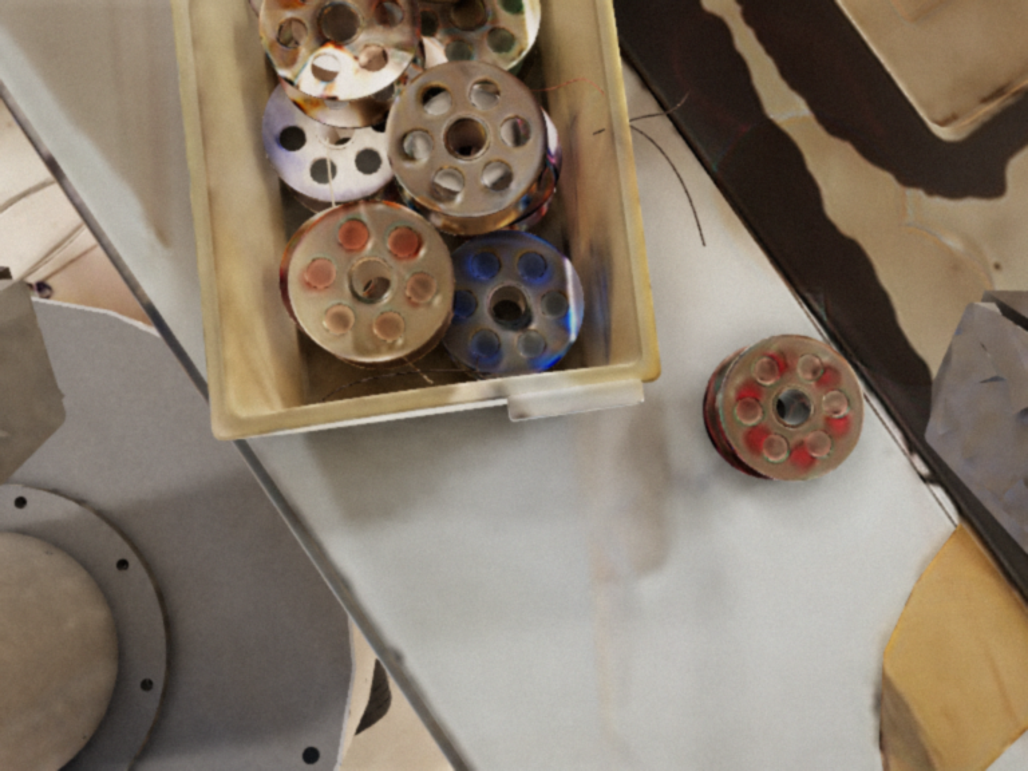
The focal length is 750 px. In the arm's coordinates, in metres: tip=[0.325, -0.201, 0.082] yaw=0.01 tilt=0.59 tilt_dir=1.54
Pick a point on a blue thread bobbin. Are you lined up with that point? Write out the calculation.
Blue thread bobbin: at (502, 263)
Spot straight below the gripper: (494, 388)
Gap right in the picture ≈ 0.001 m
Gap up in the picture ≈ 0.024 m
Picture right, in the arm's axes = (cos(yaw), sin(yaw)) = (cos(0.01), sin(0.01)) = (1.000, 0.010)
Picture up, in the arm's axes = (-sin(yaw), cos(yaw)) = (-0.010, 1.000)
Move = gap right · picture right + gap up · picture up = 0.001 · (1.000, 0.010) + 0.024 · (-0.010, 1.000) = (0.001, 0.024) m
New position = tip + move = (0.325, -0.201) + (0.001, 0.024) = (0.326, -0.177) m
Distance to move = √(0.001² + 0.024²) = 0.024 m
Lined up (within 0.02 m)? 0.024 ≥ 0.02, so no
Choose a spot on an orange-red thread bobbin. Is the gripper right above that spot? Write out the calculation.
Orange-red thread bobbin: at (412, 292)
Spot straight below the gripper: (494, 388)
Gap right in the picture ≈ -0.013 m
Gap up in the picture ≈ 0.016 m
Picture right, in the arm's axes = (cos(yaw), sin(yaw)) = (cos(0.01), sin(0.01)) = (1.000, 0.010)
Picture up, in the arm's axes = (-sin(yaw), cos(yaw)) = (-0.010, 1.000)
Move = gap right · picture right + gap up · picture up = -0.013 · (1.000, 0.010) + 0.016 · (-0.010, 1.000) = (-0.013, 0.016) m
New position = tip + move = (0.325, -0.201) + (-0.013, 0.016) = (0.312, -0.185) m
Distance to move = √((-0.013)² + 0.016²) = 0.021 m
Lined up (within 0.02 m)? 0.021 ≥ 0.02, so no
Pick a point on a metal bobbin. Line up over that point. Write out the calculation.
Metal bobbin: at (453, 208)
Spot straight below the gripper: (494, 388)
Gap right in the picture ≈ -0.008 m
Gap up in the picture ≈ 0.030 m
Picture right, in the arm's axes = (cos(yaw), sin(yaw)) = (cos(0.01), sin(0.01)) = (1.000, 0.010)
Picture up, in the arm's axes = (-sin(yaw), cos(yaw)) = (-0.010, 1.000)
Move = gap right · picture right + gap up · picture up = -0.008 · (1.000, 0.010) + 0.030 · (-0.010, 1.000) = (-0.008, 0.030) m
New position = tip + move = (0.325, -0.201) + (-0.008, 0.030) = (0.317, -0.171) m
Distance to move = √((-0.008)² + 0.030²) = 0.031 m
Lined up already (within 0.02 m)? 0.031 ≥ 0.02, so no
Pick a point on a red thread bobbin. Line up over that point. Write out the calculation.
Red thread bobbin: at (809, 370)
Spot straight below the gripper: (494, 388)
Gap right in the picture ≈ 0.056 m
Gap up in the picture ≈ 0.007 m
Picture right, in the arm's axes = (cos(yaw), sin(yaw)) = (cos(0.01), sin(0.01)) = (1.000, 0.010)
Picture up, in the arm's axes = (-sin(yaw), cos(yaw)) = (-0.010, 1.000)
Move = gap right · picture right + gap up · picture up = 0.056 · (1.000, 0.010) + 0.007 · (-0.010, 1.000) = (0.056, 0.008) m
New position = tip + move = (0.325, -0.201) + (0.056, 0.008) = (0.381, -0.193) m
Distance to move = √(0.056² + 0.008²) = 0.057 m
Lined up already (within 0.02 m)? 0.057 ≥ 0.02, so no
